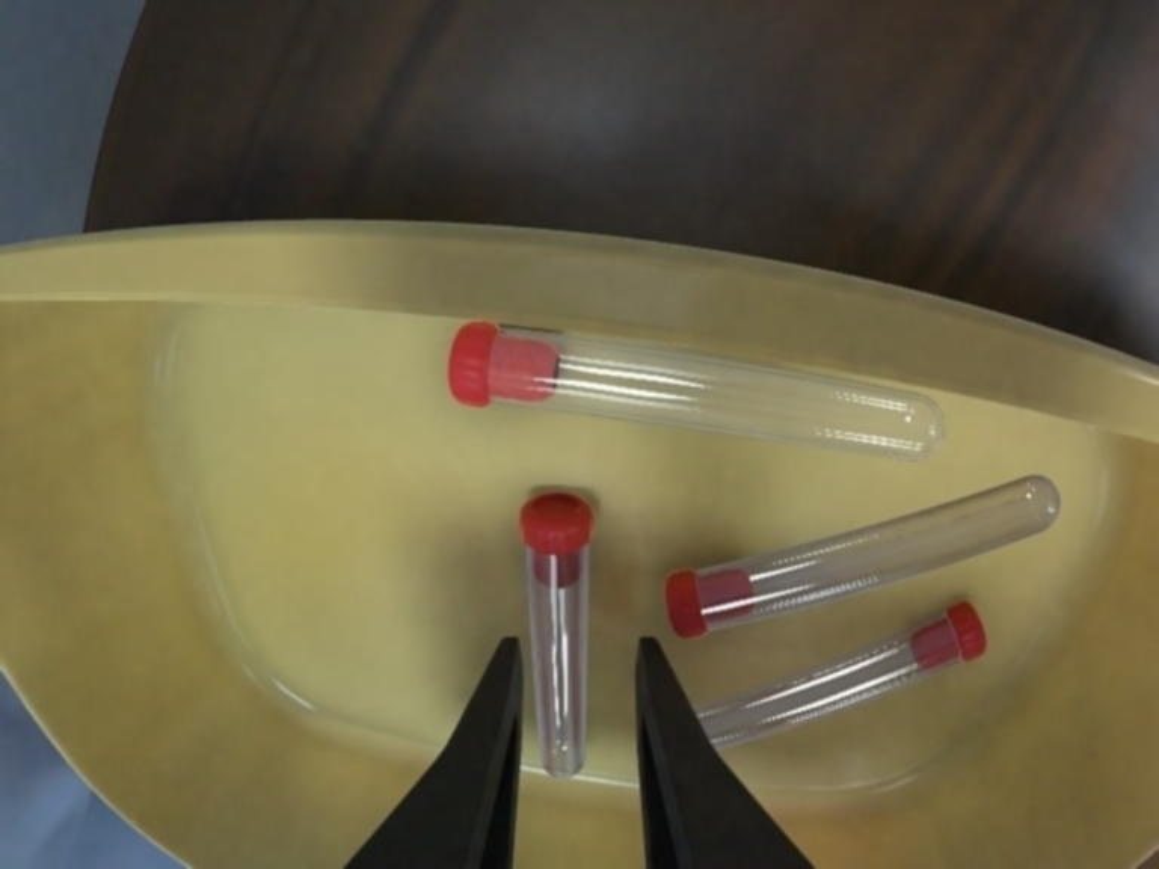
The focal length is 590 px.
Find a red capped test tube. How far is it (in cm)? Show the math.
Position in the image: (553, 667)
Endpoints: (533, 660), (587, 660)
Size in pixels = 587 - 533 = 54 px
True size: about 1.1 cm
Distance = focal length * true size / size in pixels = 590 * 1.1 / 54 = 12.0 cm
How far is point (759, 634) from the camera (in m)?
0.116
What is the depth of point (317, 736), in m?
0.149
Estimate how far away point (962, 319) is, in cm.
2.6
